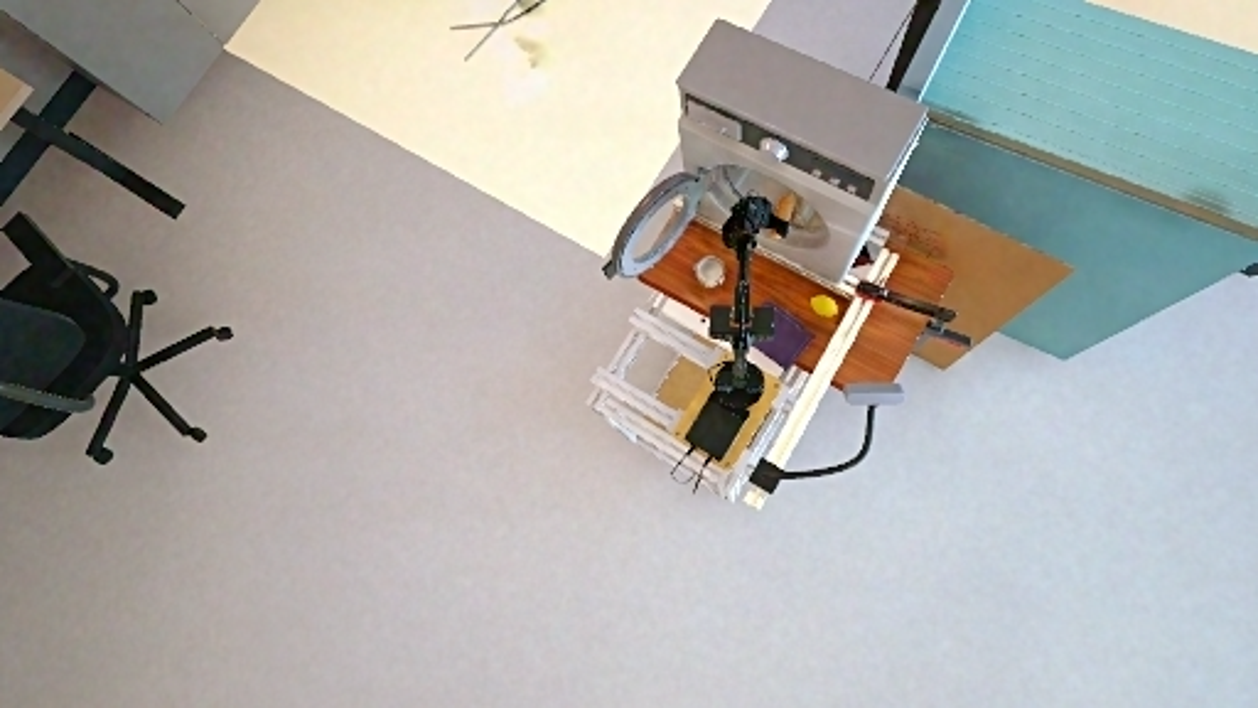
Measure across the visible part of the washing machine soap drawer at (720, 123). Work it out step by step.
Real size ≈ 10.1 cm
Edge pixels: (688, 108), (739, 132)
Size in the image = sqrt((739 - 688)^2 + (132 - 108)^2) = 56 px
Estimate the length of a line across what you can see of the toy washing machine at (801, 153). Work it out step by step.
Real size ≈ 39.3 cm
Edge pixels: (678, 92), (889, 197)
Size in the image = sqrt((889 - 678)^2 + (197 - 92)^2) = 236 px
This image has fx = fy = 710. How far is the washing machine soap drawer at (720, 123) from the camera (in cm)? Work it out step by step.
Distance = focal length * real size / size in the image = 710 * 10.1 / 56 = 128.1 cm
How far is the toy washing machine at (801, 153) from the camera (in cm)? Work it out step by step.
Distance = focal length * real size / size in the image = 710 * 39.3 / 236 = 118.2 cm
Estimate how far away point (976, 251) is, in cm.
148.8
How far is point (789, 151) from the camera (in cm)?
118.2
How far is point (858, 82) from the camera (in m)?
1.145
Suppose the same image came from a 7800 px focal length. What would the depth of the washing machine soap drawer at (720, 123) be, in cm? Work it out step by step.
Distance = focal length * real size / size in the image = 7800 * 10.1 / 56 = 1406.8 cm
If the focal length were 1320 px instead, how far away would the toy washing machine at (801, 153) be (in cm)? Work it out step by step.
Distance = focal length * real size / size in the image = 1320 * 39.3 / 236 = 219.8 cm
